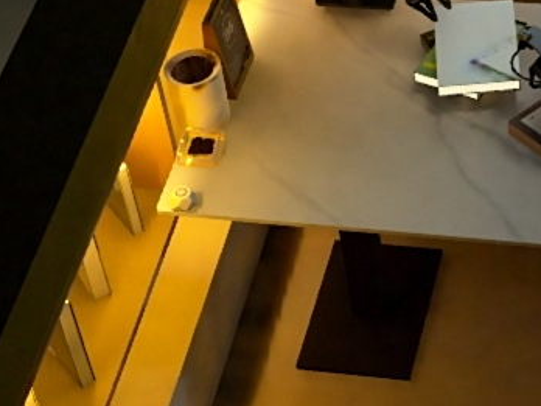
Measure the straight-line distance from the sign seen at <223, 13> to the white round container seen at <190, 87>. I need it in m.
~0.22 m
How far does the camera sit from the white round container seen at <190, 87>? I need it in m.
~4.34 m
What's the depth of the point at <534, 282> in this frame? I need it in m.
~4.97 m
